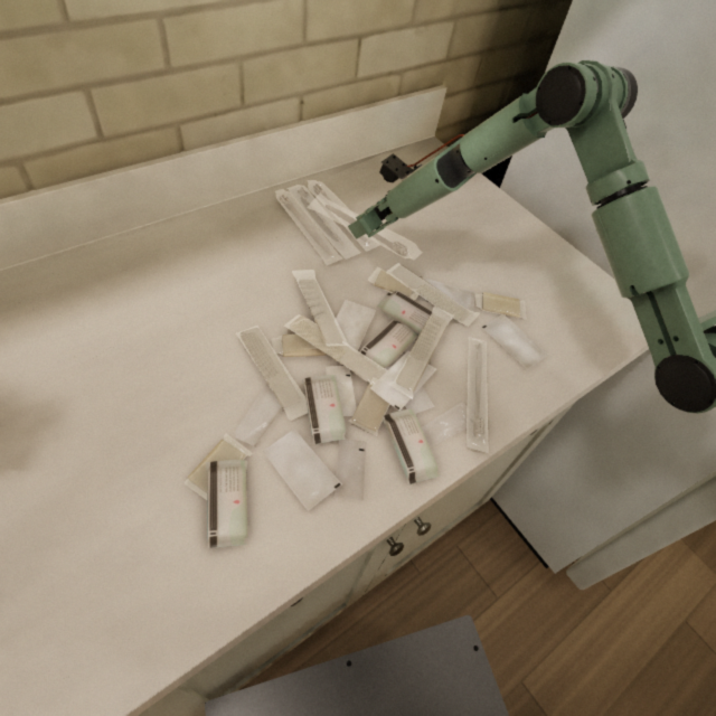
| relative depth the wrapped toothbrush at (393, 243) wrt the white sachet at (299, 470) | 144 millimeters |
| the spot at pixel (464, 713) vs the wrapped beige soap bar at (196, 479) nearer camera | The wrapped beige soap bar at (196, 479) |
| the spot at pixel (199, 392) camera depth | 657 millimeters |
| distance from camera to the wrapped cream comb at (293, 397) | 659 millimeters |
| line length the wrapped beige soap bar at (196, 479) to the wrapped toothbrush at (393, 243) | 415 millimeters |
